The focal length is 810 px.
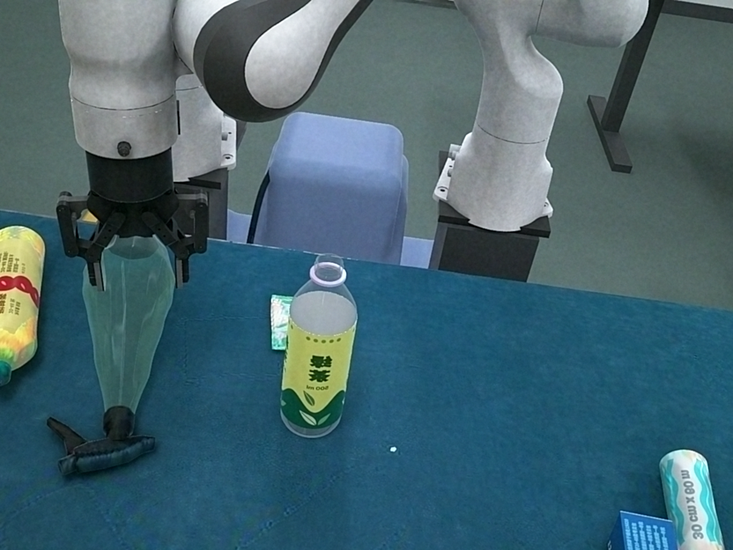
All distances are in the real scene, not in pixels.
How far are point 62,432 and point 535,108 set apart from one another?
2.376 ft

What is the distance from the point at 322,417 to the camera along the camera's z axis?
0.834 metres

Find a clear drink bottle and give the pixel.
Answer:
(316, 350)

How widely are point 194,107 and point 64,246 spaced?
454 millimetres

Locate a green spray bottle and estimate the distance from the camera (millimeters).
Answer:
(148, 289), 904 millimeters

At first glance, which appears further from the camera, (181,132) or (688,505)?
(181,132)

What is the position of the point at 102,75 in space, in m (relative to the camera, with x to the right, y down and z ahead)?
(-0.212, -0.160, 0.650)

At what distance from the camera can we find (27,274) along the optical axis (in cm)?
92.2

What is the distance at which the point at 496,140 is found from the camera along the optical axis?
45.19 inches

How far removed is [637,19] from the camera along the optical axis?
1.019 meters

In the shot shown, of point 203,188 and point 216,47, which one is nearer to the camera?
point 216,47

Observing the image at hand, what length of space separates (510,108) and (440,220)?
0.202 meters

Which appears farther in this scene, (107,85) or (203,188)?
(203,188)

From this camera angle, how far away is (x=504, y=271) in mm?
1258

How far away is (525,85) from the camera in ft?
3.576

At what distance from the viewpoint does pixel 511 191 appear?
118.4 centimetres

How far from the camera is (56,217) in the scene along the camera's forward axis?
3.649ft

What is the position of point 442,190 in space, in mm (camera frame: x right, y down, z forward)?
(119, -133, 1274)

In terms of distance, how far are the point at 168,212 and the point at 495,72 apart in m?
0.538
